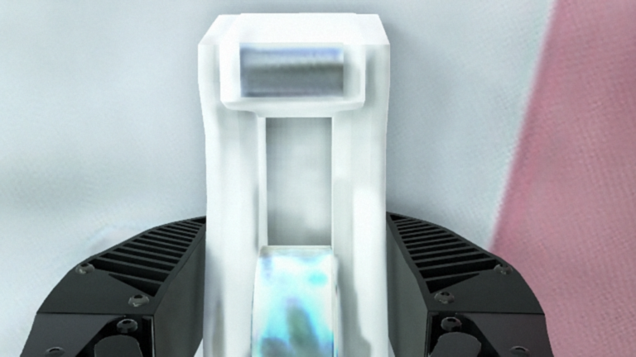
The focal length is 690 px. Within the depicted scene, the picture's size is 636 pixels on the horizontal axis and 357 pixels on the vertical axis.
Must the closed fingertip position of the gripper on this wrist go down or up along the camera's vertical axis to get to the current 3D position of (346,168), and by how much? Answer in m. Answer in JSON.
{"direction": "up", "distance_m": 0.024}

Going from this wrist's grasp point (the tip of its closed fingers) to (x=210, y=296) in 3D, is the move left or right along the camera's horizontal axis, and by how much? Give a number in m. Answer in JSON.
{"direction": "left", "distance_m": 0.020}

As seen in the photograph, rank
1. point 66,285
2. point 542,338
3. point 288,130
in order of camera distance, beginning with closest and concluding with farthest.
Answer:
point 542,338 < point 66,285 < point 288,130

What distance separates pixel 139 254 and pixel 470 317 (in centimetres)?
7.7

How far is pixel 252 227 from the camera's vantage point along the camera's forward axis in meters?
0.168

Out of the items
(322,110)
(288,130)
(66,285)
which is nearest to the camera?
(66,285)

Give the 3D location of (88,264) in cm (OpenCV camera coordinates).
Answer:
(-5.0, 1.9, 14.9)

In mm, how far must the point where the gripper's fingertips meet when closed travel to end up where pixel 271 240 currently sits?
10

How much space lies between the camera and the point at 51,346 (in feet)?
0.383

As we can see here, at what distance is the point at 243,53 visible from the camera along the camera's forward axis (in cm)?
14.6

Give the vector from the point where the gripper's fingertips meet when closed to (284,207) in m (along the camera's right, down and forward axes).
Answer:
(-0.004, -0.013, 0.003)

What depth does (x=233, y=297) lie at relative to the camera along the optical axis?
0.164m

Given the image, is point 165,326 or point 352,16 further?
point 352,16

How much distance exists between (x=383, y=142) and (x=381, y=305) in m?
0.039

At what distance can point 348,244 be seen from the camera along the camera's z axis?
166 millimetres

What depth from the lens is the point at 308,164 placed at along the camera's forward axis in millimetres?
195

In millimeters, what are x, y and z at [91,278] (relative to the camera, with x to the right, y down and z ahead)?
(-48, 21, 145)

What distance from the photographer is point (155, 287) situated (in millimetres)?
143

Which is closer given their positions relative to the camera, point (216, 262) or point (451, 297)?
point (451, 297)

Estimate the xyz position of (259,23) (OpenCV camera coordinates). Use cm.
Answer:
(-1.4, -3.8, 17.1)

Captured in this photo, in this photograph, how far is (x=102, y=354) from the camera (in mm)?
114

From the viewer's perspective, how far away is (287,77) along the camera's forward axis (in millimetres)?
147

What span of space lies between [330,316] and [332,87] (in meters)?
0.050

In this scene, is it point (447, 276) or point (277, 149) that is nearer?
point (447, 276)

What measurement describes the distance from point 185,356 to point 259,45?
0.073 m

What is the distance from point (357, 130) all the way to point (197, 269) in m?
0.051

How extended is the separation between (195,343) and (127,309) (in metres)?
0.041
